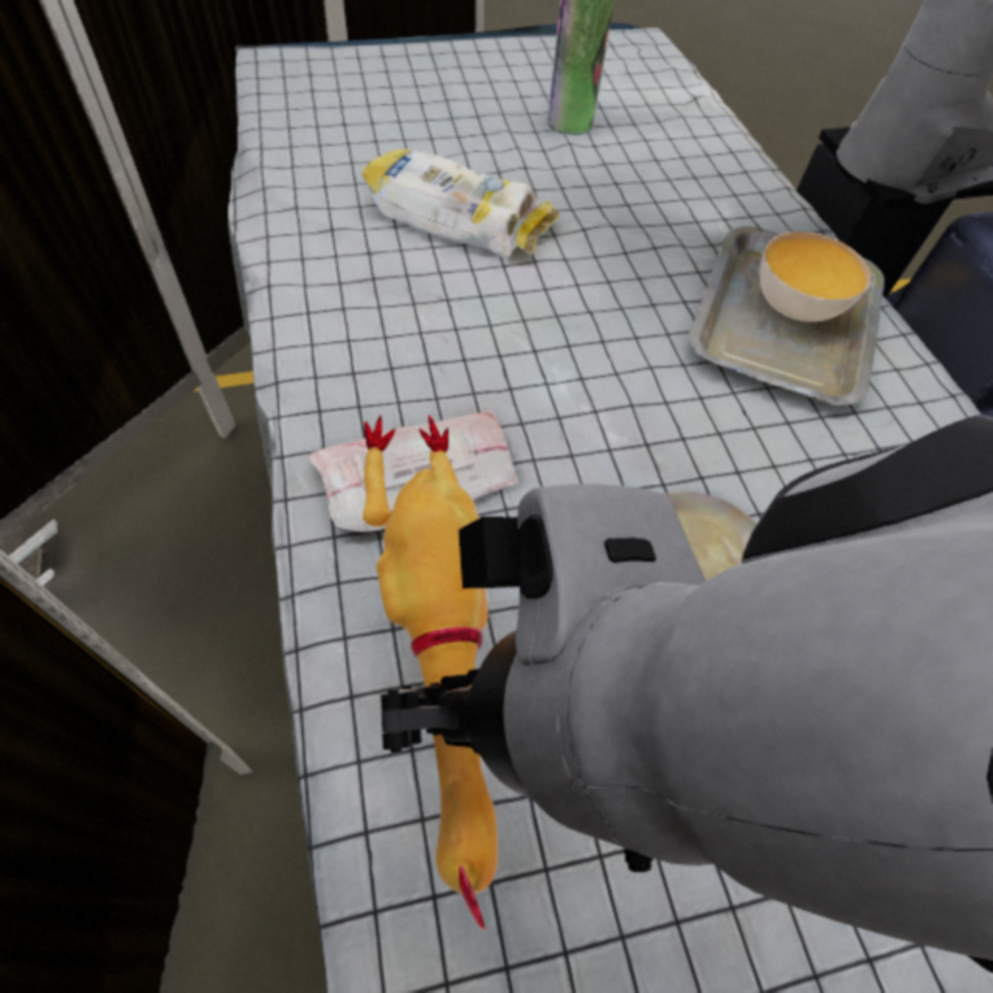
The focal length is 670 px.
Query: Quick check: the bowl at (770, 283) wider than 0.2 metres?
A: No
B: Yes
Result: A
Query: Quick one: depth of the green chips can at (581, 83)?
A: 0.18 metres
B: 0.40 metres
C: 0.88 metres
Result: C
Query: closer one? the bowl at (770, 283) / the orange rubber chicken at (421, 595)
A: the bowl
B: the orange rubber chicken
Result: B
